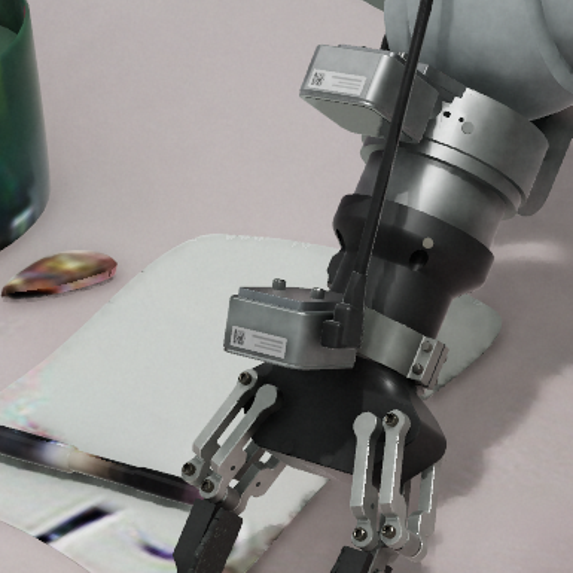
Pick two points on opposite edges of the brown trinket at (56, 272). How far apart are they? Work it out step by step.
Real size ~ 5.9 cm
Opposite edges: (3, 286), (113, 259)
Size in the image = sqrt((113 - 3)**2 + (286 - 259)**2) = 113 px
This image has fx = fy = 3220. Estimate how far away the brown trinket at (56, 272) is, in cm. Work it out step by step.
Distance = focal length * real size / size in the image = 3220 * 5.9 / 113 = 168.1 cm
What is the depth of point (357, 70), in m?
1.30
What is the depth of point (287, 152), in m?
1.71
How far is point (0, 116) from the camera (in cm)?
165.6
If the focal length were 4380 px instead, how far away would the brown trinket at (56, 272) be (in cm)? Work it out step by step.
Distance = focal length * real size / size in the image = 4380 * 5.9 / 113 = 228.7 cm
